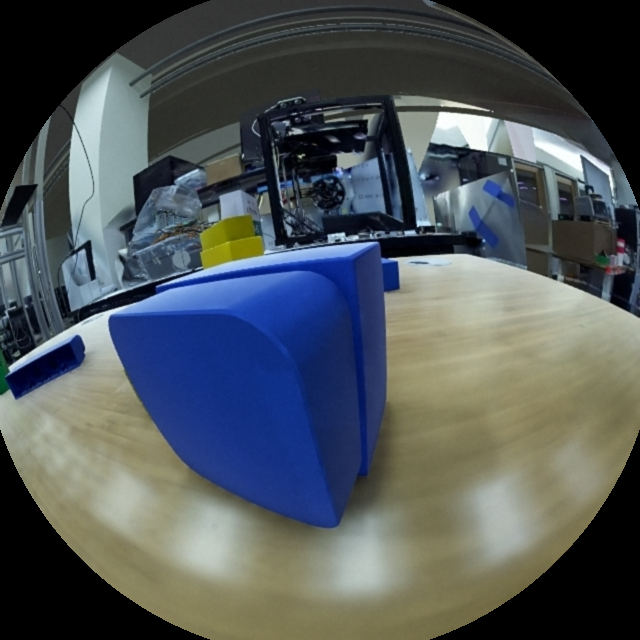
Between the spot at (521, 306) and the spot at (428, 291), what's the distance in cm? Just the number. 10
Between the large blue toy brick @ (252, 368) and the spot at (538, 336), what's the distance in cm? Just the number. 17
Between the spot at (80, 431) and the spot at (544, 334), what's the distance in cm? Just the number. 30
Between the spot at (440, 327) and the spot at (182, 465), what's the distance in cm? Just the number. 16
